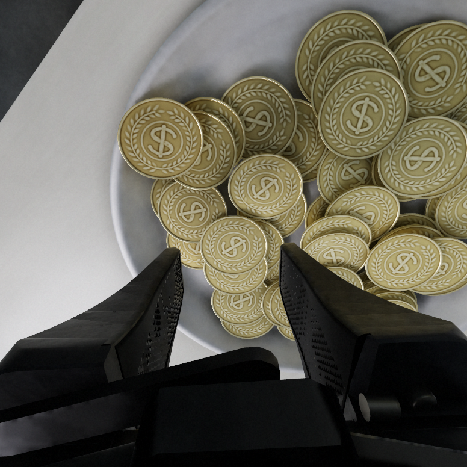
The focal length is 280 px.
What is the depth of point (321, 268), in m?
0.09
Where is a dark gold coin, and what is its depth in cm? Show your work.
Location: (275, 112)
Endpoints: (249, 77), (275, 153)
Span in pixels = sqrt((275 - 249)^2 + (153 - 77)^2) = 80 px
Real span ≈ 3.3 cm
Depth = focal length * real span / span in pixels = 280 * 3.3 / 80 = 11.6 cm
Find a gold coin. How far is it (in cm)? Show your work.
Location: (227, 243)
Endpoints: (199, 245), (267, 245)
Span in pixels = 267 - 199 = 68 px
Real span ≈ 3.4 cm
Depth = focal length * real span / span in pixels = 280 * 3.4 / 68 = 14.0 cm
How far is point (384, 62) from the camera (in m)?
0.11
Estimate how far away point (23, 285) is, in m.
0.18
